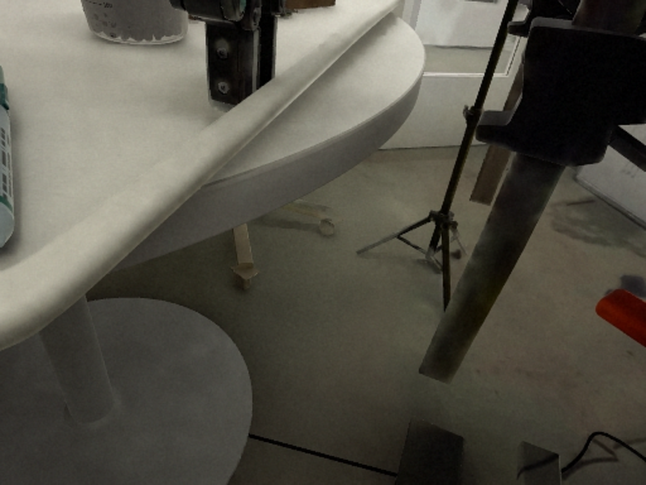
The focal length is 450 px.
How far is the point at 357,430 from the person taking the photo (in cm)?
89.8

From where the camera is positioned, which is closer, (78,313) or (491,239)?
(491,239)

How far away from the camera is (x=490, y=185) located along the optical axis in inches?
15.27

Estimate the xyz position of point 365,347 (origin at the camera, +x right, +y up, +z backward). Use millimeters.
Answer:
(100, -250, -1067)

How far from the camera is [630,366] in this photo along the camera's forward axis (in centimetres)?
111.4

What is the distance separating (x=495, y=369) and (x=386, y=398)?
28.8 cm

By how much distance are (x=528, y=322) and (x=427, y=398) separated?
410mm

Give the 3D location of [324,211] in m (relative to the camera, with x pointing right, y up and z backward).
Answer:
(0.006, 0.092, -1.339)

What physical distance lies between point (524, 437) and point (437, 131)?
1.398m

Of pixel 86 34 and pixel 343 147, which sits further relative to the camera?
pixel 86 34

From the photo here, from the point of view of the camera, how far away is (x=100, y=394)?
31.60 inches

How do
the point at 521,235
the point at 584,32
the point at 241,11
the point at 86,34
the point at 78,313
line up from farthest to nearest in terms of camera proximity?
the point at 78,313
the point at 86,34
the point at 521,235
the point at 241,11
the point at 584,32

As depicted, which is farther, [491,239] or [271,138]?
[271,138]

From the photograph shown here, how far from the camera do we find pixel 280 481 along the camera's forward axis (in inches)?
31.57

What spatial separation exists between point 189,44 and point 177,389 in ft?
2.483

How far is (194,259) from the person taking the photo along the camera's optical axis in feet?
4.104

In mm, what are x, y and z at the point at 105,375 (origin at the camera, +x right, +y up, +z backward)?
(-390, -238, -805)

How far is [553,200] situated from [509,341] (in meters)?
0.872

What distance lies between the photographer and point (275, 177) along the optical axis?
210 millimetres

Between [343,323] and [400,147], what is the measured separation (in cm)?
110.2

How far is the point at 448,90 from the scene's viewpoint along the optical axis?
1887 millimetres

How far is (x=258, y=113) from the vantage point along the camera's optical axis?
171 millimetres

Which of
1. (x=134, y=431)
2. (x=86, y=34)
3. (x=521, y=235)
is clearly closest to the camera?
(x=521, y=235)
